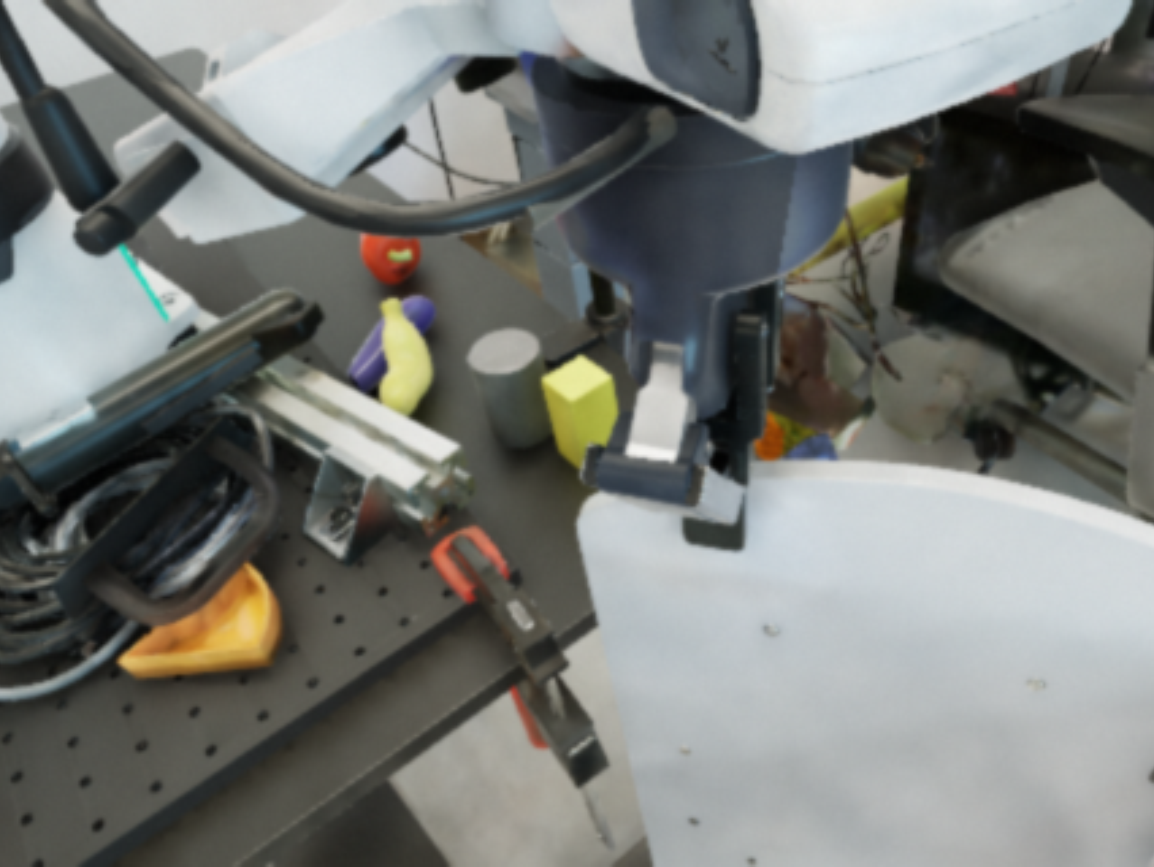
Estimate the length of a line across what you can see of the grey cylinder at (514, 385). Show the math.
Real size ≈ 7.4 cm
Edges: (496, 330), (534, 444)
Apparent size = sqrt((534 - 496)^2 + (444 - 330)^2) = 120 px
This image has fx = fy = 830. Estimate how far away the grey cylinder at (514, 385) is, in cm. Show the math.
Depth = focal length * real size / apparent size = 830 * 7.4 / 120 = 51.2 cm
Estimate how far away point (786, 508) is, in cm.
28.1
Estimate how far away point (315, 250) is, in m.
0.74
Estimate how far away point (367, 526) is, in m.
0.45
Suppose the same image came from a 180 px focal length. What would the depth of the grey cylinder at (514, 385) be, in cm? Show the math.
Depth = focal length * real size / apparent size = 180 * 7.4 / 120 = 11.1 cm
